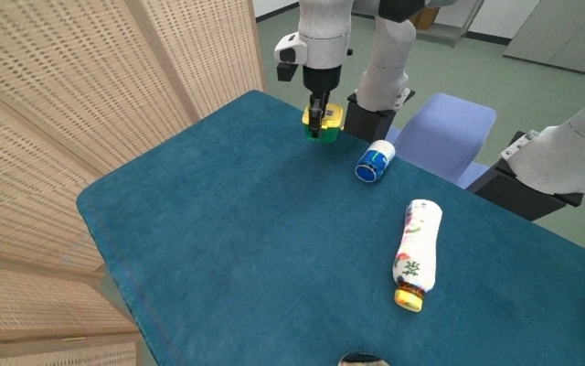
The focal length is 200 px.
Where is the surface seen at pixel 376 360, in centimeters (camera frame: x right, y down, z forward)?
(12.2, 25.8, 28.8)

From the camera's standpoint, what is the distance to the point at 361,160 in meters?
0.513

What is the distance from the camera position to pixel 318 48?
323 mm

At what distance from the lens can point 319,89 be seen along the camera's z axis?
384 millimetres

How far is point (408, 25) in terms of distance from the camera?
0.543 metres

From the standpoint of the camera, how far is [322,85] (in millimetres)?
378

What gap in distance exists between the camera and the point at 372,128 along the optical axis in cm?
75.0

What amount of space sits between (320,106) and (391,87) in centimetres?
38.8

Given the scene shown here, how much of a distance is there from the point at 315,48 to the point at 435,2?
0.389 metres

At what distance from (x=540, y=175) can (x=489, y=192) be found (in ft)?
0.373

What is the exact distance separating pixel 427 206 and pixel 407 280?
0.163m

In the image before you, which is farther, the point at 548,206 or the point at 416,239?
the point at 548,206

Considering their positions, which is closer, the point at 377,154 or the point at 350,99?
the point at 377,154

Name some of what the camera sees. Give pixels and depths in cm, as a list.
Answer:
- white bottle (420, 233): 38.8 cm

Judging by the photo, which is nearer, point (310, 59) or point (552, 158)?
point (310, 59)

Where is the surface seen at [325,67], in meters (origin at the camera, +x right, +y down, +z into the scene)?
(0.058, -0.202, 0.345)

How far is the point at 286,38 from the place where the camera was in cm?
36.8

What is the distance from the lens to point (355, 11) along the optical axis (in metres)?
0.346
